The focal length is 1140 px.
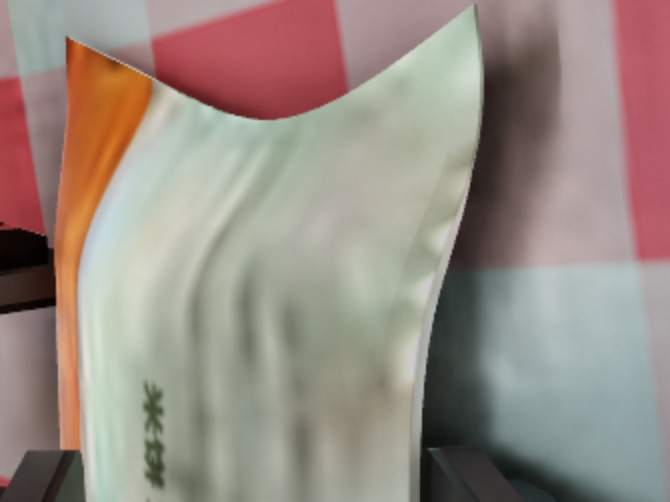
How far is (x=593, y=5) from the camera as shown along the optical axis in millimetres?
133

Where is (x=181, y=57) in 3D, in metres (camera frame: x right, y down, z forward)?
(-0.025, -0.031, 0.182)

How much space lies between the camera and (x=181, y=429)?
0.156m

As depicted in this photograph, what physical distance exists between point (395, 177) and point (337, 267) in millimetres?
13

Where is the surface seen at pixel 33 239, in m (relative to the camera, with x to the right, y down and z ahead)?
(-0.052, -0.002, 0.193)

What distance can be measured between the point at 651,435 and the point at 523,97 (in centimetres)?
4.3

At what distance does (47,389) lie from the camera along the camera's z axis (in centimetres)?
22.4

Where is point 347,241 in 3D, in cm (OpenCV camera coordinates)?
(0.1, -0.1, 13.8)

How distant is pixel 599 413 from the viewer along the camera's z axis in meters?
0.141

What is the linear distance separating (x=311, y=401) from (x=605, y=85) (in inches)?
2.05

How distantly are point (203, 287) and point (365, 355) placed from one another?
25mm

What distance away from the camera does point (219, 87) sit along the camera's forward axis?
17.7 cm

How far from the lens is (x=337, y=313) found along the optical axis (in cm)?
14.0

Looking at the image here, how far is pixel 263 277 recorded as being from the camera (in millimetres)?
144

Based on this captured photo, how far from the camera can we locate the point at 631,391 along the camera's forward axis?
138mm

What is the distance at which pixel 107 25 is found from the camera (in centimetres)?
19.3
